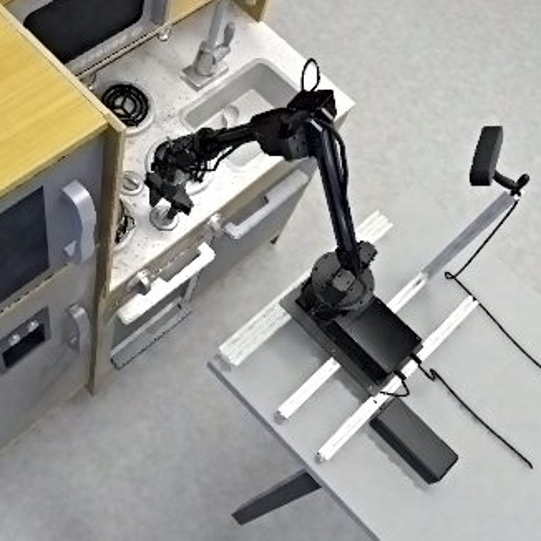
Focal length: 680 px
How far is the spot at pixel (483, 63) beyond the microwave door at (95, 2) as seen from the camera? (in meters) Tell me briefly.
About 1.60 m further away.
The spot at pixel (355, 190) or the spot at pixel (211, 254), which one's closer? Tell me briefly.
The spot at pixel (211, 254) is closest.
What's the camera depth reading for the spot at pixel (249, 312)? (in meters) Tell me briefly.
1.87 m, roughly.
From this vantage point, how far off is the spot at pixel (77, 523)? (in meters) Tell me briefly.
1.50 m, roughly.
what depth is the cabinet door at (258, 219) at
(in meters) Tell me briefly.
1.45 m.
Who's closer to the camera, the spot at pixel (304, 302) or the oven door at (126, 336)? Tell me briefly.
The spot at pixel (304, 302) is in front.
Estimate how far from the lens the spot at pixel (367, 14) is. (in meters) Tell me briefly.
I'd estimate 2.53 m.
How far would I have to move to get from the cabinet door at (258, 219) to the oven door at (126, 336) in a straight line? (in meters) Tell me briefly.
Best guess: 0.40 m.
